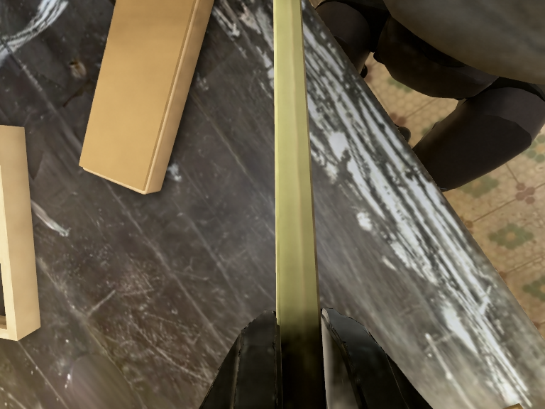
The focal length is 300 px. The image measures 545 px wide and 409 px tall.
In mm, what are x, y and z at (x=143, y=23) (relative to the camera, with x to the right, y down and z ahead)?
(-95, -133, 225)

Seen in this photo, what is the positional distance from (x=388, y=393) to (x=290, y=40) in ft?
0.351

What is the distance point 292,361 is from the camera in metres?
0.069

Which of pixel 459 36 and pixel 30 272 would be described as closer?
pixel 459 36

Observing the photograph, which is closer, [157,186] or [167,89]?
[167,89]

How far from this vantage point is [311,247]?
0.079 meters

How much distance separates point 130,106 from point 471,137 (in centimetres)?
39.2

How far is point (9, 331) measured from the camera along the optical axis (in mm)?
300

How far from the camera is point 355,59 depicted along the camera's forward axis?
38.6 centimetres

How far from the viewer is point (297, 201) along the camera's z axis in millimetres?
84

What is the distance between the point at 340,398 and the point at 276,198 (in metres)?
0.049

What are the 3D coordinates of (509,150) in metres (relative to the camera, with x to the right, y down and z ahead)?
(0.293, -0.066, 0.377)

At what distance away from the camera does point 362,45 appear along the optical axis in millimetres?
382

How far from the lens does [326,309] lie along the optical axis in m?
0.082

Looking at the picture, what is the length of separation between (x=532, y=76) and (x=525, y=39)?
9.0 cm

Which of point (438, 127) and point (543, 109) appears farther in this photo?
point (438, 127)

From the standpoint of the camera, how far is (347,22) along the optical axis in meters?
0.367
